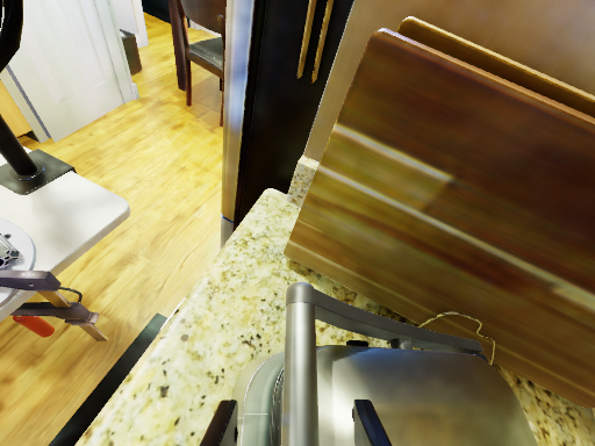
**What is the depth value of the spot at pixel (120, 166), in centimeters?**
Depth: 155.4cm.

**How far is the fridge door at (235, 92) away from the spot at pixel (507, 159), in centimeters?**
39.4cm

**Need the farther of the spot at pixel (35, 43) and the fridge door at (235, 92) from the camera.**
The spot at pixel (35, 43) is farther.

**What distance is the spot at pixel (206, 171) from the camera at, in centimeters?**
170.9cm or so.

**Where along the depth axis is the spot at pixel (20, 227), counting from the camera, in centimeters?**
Close to 36.8cm.

